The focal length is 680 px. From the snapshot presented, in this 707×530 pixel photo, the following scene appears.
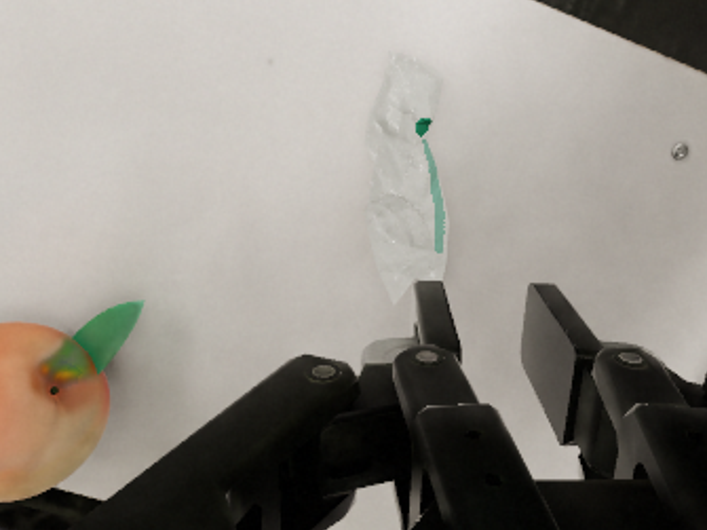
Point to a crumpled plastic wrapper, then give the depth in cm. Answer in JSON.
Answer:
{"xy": [418, 252], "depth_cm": 29.5}

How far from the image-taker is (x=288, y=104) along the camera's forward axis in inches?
11.20

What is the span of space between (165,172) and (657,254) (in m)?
0.223

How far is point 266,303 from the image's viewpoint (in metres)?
0.315

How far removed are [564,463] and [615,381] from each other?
0.256 m

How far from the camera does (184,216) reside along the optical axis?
0.988 ft

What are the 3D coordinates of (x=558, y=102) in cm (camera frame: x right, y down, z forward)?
(8.7, -6.9, 28.4)

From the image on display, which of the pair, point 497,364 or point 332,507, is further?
point 497,364

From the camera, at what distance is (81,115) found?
0.939 feet

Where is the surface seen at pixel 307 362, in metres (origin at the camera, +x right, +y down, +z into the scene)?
(-0.008, 0.017, 0.118)

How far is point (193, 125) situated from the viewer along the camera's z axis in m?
0.288

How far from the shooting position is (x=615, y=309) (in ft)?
1.038

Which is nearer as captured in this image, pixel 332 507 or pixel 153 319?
pixel 332 507

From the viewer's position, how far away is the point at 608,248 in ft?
1.004

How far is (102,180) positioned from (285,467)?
210mm

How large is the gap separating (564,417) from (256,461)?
69mm

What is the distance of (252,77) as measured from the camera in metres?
0.281

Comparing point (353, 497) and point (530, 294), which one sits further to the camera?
point (530, 294)
